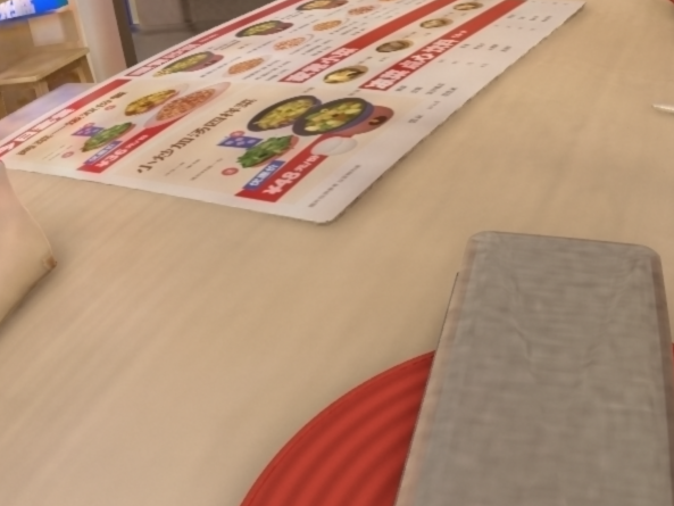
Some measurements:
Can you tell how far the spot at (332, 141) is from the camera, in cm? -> Around 33.1 cm.
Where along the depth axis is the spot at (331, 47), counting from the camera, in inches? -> The depth is 18.8 in.
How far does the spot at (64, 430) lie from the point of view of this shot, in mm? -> 190 mm, roughly.
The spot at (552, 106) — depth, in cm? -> Depth: 34.7 cm.
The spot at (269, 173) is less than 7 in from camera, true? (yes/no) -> no
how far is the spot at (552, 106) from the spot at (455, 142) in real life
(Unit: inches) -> Just about 2.9 in.
